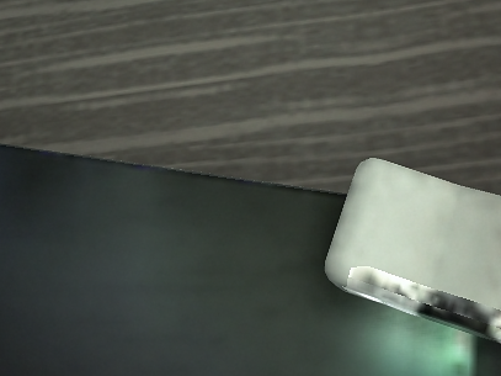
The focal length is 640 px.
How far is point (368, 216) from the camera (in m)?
0.140
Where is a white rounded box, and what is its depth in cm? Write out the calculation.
Location: (463, 238)
Edge pixels: (419, 316), (462, 186)
Apparent size = sqrt((462 - 419)^2 + (316 - 186)^2) = 137 px
True size: about 3.0 cm
Depth = focal length * true size / apparent size = 640 * 3.0 / 137 = 14.0 cm
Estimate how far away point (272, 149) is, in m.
1.018
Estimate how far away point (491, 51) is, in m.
1.017
